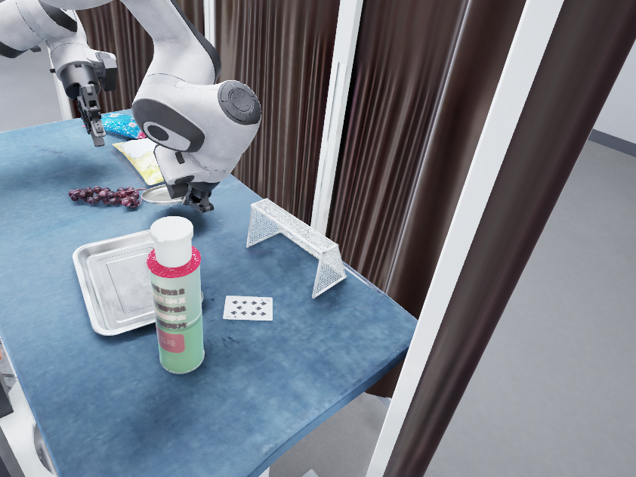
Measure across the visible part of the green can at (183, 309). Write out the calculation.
Physical size ≈ 6.5 cm
Edges: (154, 311), (201, 309)
Size in the image = √((201 - 154)² + (311 - 309)²) = 47 px
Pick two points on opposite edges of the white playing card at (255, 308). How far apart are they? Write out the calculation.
Physical size ≈ 8.5 cm
Edges: (224, 307), (272, 309)
Size in the image = √((272 - 224)² + (309 - 307)²) = 48 px
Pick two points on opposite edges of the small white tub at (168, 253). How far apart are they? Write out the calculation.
Physical size ≈ 4.6 cm
Edges: (155, 255), (191, 252)
Size in the image = √((191 - 155)² + (255 - 252)²) = 36 px
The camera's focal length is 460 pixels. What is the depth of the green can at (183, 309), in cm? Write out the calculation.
Distance = focal length · physical size / size in the image = 460 · 6.5 / 47 = 63.6 cm
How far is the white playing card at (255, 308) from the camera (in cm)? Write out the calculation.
Distance = focal length · physical size / size in the image = 460 · 8.5 / 48 = 81.5 cm
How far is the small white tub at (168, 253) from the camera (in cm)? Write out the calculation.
Distance = focal length · physical size / size in the image = 460 · 4.6 / 36 = 58.8 cm
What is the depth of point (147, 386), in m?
0.682
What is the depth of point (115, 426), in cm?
62.8
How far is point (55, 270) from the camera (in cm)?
86.7
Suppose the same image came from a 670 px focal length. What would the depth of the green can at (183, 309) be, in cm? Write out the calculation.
Distance = focal length · physical size / size in the image = 670 · 6.5 / 47 = 92.7 cm
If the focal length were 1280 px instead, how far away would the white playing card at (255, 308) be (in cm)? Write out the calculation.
Distance = focal length · physical size / size in the image = 1280 · 8.5 / 48 = 226.7 cm
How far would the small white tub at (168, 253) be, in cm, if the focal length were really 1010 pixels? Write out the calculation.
Distance = focal length · physical size / size in the image = 1010 · 4.6 / 36 = 129.1 cm
